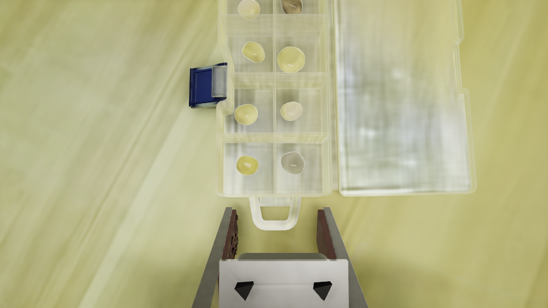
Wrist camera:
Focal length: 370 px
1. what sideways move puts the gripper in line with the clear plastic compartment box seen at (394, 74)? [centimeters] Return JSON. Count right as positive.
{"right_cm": 6.5}
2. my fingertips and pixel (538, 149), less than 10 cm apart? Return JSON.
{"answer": false}
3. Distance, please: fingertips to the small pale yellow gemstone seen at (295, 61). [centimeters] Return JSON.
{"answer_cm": 10.0}
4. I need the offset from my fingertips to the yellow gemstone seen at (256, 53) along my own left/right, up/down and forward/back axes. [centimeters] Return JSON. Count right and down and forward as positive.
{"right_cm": -1.3, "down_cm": -8.2, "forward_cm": 6.3}
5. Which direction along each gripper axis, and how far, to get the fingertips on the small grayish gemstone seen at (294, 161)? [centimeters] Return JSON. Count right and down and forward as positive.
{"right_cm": 1.0, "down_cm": -2.4, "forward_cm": 3.1}
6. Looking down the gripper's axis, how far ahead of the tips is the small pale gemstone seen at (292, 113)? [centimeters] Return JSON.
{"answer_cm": 4.7}
